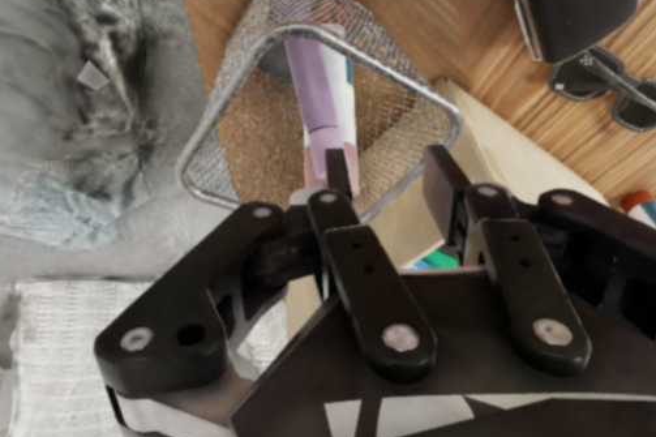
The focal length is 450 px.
How much does the wrist need to advance for the fingertips to be even with the black sunglasses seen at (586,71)? Roughly is fine. Spell it out.
=> fifteen centimetres
how far r the fingers from the purple marker seen at (320,111)
Roughly is fine. Spell it out.
=> five centimetres
You're looking through the wrist camera. How would you move to aim straight at the black sunglasses? Roughly is fine. Spell it out.
=> right: sixteen centimetres; up: zero centimetres
